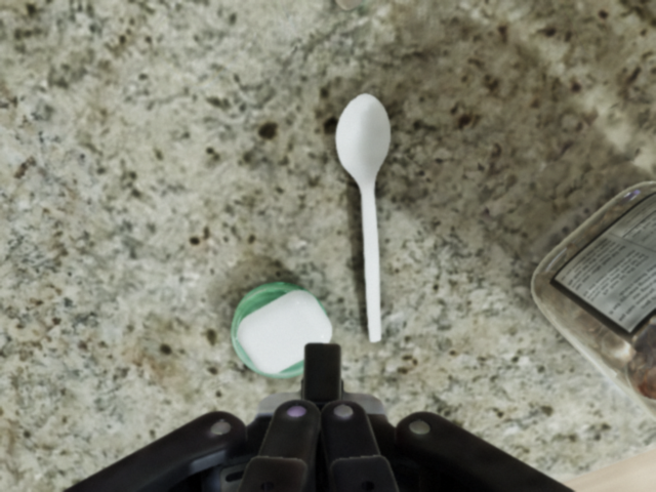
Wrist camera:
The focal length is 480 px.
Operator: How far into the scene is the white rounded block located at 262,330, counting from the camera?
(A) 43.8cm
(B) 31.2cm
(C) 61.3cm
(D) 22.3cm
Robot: B
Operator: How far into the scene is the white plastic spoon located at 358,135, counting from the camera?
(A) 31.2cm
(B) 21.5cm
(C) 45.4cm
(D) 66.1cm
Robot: A
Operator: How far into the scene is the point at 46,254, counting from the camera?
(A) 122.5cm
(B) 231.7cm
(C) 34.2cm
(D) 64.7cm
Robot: C
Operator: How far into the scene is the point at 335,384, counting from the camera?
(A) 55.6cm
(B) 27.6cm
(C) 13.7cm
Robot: C
